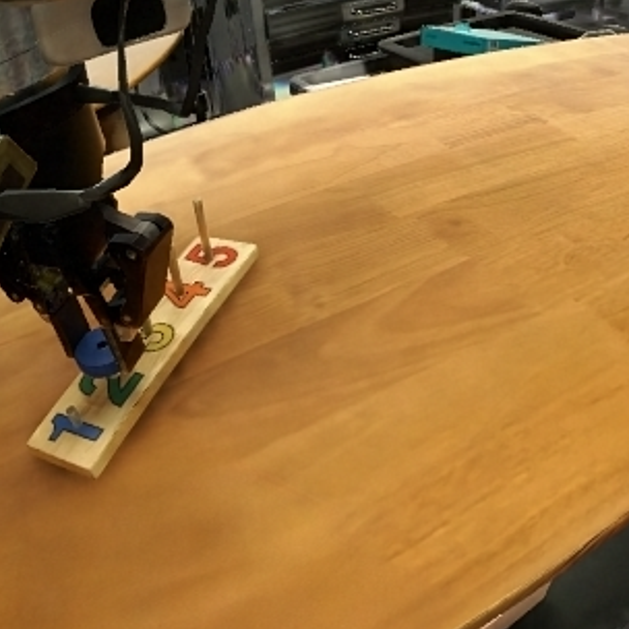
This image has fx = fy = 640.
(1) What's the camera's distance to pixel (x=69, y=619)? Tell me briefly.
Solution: Measured from the camera, pixel (x=69, y=619) is 281 millimeters away.
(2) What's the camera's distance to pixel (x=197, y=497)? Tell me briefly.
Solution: Measured from the camera, pixel (x=197, y=497) is 330 millimeters away.
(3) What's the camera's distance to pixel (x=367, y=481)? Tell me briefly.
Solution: Measured from the camera, pixel (x=367, y=481) is 327 millimeters away.
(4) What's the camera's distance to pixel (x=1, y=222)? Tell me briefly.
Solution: Measured from the camera, pixel (x=1, y=222) is 192 millimeters away.
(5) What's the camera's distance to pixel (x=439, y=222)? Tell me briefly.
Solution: Measured from the camera, pixel (x=439, y=222) is 502 millimeters away.
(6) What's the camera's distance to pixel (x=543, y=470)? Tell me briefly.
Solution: Measured from the camera, pixel (x=543, y=470) is 318 millimeters away.
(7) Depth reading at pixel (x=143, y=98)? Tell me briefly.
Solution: Seen from the camera, pixel (x=143, y=98) lies at a depth of 228 millimeters.
